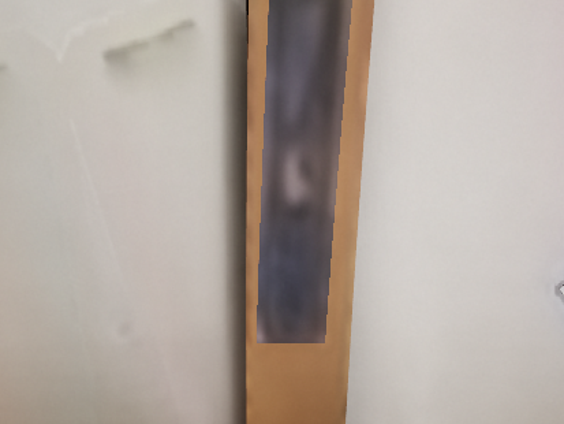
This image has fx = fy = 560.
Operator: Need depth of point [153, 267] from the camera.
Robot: It's 101 mm away.
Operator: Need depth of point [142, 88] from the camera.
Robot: It's 93 mm away.
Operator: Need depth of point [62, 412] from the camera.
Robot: It's 108 mm away.
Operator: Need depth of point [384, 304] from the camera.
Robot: It's 105 mm away.
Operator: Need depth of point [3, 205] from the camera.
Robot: It's 97 mm away.
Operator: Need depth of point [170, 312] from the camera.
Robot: It's 104 mm away.
